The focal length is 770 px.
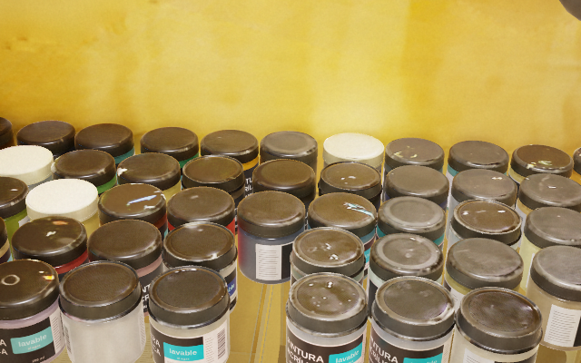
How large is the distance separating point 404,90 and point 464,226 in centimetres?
21.9

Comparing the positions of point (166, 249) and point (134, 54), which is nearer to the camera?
point (166, 249)

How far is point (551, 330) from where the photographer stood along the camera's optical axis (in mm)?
691

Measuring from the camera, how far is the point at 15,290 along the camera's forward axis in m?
0.642

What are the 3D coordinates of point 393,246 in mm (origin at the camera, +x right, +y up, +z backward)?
(96, -60, -713)

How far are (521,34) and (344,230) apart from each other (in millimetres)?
320

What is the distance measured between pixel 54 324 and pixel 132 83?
0.356 m

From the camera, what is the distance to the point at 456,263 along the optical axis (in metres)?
0.690

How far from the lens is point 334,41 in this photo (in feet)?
2.881

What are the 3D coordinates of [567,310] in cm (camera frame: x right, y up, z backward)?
(24.4, -11.4, -67.5)

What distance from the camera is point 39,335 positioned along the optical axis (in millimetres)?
651

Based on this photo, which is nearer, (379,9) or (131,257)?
(131,257)

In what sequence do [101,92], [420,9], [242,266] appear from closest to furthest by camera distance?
[242,266], [420,9], [101,92]

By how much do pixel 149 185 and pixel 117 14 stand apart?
0.714ft

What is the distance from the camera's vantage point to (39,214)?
0.755 metres

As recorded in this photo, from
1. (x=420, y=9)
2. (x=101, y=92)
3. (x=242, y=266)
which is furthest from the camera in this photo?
(x=101, y=92)

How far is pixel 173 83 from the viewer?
0.918 m

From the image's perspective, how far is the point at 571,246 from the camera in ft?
2.357

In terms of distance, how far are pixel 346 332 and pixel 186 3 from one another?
0.439 metres

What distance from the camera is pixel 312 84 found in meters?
0.906

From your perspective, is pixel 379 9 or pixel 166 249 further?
pixel 379 9

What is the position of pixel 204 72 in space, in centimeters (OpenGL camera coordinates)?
(-10.2, 13.0, -90.8)

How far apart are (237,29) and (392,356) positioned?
16.84 inches
